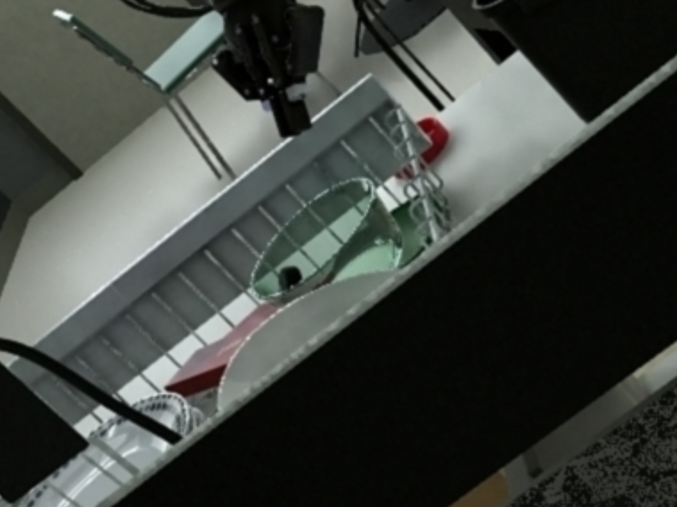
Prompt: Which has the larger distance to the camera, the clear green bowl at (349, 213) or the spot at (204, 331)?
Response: the spot at (204, 331)

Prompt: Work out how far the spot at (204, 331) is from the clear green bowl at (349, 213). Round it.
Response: about 0.3 m

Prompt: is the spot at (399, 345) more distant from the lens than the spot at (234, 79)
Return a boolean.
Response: false

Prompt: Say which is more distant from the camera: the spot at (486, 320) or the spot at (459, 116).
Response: the spot at (459, 116)

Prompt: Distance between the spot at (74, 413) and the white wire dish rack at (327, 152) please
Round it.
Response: about 0.4 m

